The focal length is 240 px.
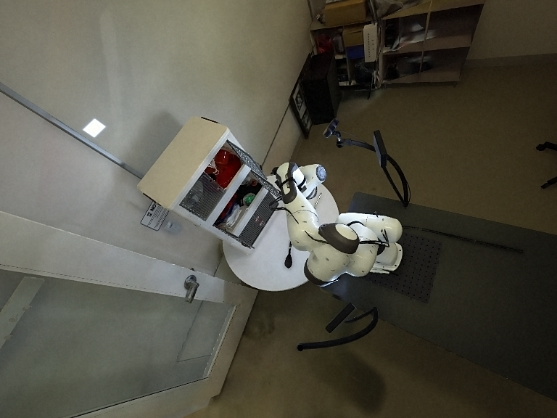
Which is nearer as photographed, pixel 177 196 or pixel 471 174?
pixel 177 196

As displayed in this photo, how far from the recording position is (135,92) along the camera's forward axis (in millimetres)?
1182

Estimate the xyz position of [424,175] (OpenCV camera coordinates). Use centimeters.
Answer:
(138.1, -31.9, 228.5)

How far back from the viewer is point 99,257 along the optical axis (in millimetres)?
1035

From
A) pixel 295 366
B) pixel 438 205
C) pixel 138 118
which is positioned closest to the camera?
pixel 138 118

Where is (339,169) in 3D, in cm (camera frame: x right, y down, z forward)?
(66.7, -43.0, 263.4)

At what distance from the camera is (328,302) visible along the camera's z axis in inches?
83.27

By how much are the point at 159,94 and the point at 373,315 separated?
5.087 feet

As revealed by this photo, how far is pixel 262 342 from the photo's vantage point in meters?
2.166

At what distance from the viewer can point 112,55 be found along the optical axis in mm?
1065

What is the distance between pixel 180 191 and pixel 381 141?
871mm

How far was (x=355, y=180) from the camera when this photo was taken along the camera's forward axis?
2516 millimetres

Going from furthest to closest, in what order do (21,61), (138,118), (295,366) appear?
(295,366) > (138,118) > (21,61)

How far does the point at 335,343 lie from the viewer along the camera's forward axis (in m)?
1.009

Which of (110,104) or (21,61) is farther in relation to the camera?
(110,104)

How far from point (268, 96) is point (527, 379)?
2.319 metres

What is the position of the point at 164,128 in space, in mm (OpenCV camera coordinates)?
(-634, -448, 1352)

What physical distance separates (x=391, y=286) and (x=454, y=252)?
1.114 ft

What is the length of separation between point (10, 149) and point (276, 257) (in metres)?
1.360

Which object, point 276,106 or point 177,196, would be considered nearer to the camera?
point 177,196

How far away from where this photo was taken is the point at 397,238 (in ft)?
2.999

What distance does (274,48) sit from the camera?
2.102 m

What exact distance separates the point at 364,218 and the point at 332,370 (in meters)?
1.553
